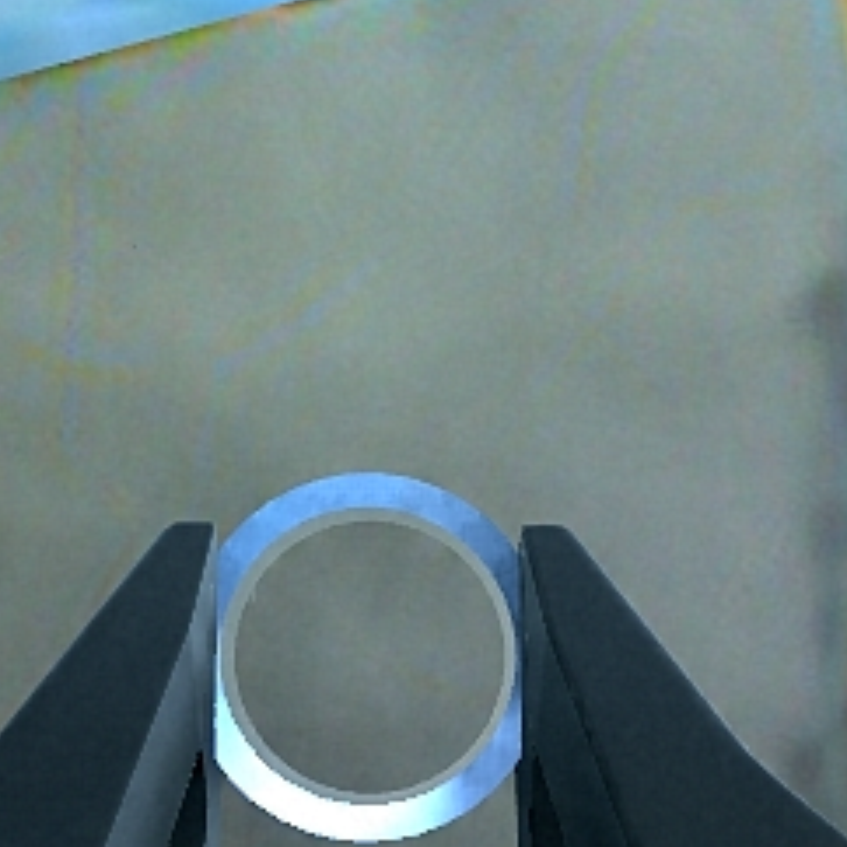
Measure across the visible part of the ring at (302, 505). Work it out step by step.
Real size ≈ 2.4 cm
Edge pixels: (369, 472), (369, 840)
Apparent size = 840 - 472 = 368 px
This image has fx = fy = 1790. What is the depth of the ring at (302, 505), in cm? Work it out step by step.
Distance = focal length * real size / apparent size = 1790 * 2.4 / 368 = 11.7 cm
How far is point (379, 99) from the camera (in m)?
0.164
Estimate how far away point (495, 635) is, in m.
0.156
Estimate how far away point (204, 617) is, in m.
0.107
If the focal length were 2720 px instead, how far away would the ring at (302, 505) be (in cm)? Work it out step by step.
Distance = focal length * real size / apparent size = 2720 * 2.4 / 368 = 17.7 cm
